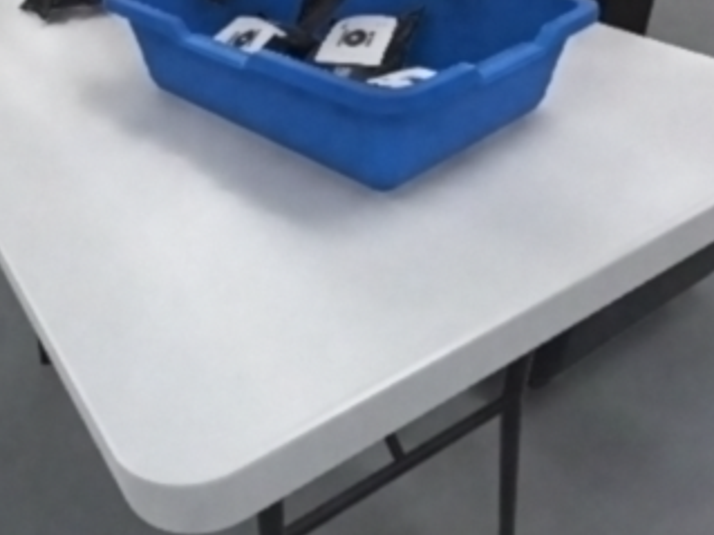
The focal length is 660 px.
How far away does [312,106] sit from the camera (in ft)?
1.386

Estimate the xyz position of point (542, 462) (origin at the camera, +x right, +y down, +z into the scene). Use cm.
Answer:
(32.8, 35.3, 119.0)

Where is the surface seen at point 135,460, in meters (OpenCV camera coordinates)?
(-0.093, 0.081, 0.264)

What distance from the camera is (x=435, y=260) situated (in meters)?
0.378

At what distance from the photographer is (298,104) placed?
43.1cm

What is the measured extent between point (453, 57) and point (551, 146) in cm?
14.3

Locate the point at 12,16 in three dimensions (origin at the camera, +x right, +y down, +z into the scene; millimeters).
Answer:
(-395, -283, 745)

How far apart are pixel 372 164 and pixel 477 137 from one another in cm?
10.2

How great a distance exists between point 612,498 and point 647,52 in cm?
78.7

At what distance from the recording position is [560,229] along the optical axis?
405 millimetres

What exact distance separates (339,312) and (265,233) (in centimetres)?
8.5

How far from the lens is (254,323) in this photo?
334 millimetres

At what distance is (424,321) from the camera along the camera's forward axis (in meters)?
0.337

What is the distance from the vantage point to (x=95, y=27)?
71.1 centimetres

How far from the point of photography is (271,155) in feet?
1.571

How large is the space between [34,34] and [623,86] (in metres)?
0.582

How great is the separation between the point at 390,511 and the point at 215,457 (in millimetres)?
905

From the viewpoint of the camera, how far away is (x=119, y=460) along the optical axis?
265 millimetres
